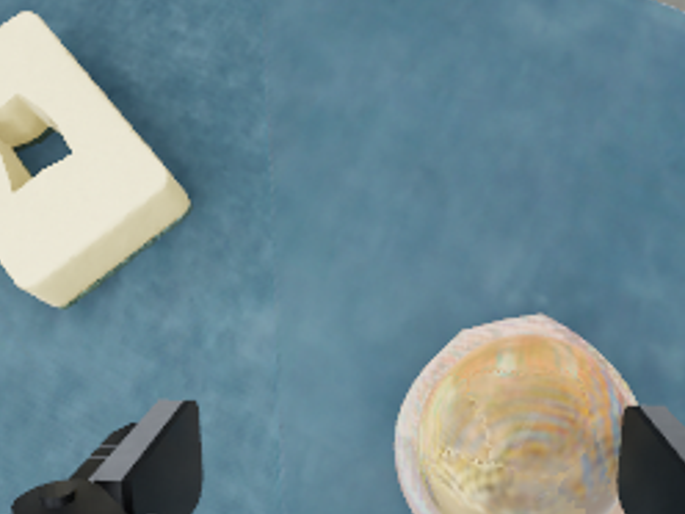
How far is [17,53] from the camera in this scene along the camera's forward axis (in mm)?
320

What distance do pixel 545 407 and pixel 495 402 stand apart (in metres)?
0.014

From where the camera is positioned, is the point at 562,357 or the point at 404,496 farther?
the point at 404,496

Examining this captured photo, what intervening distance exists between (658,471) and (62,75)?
0.910 ft

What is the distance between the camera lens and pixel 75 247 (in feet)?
0.934

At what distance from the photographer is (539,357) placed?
0.717ft

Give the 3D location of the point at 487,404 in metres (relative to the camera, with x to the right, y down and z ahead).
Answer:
(0.043, 0.044, 0.213)

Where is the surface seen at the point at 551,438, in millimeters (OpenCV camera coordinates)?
(60, 52, 204)

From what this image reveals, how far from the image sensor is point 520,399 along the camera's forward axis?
210mm

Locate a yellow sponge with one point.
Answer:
[9,92]

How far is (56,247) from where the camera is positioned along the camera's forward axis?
0.286 metres

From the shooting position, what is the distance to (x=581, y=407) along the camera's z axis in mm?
208

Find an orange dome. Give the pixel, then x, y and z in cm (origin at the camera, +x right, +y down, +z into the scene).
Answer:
(542, 487), at (5.8, 6.7, 20.4)

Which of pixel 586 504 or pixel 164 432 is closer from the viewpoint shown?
pixel 164 432

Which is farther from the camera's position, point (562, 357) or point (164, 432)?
point (562, 357)

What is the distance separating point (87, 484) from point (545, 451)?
0.447 feet

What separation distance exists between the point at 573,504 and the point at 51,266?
8.01 inches

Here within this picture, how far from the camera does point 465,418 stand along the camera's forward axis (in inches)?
8.49

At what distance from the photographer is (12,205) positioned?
0.967 ft
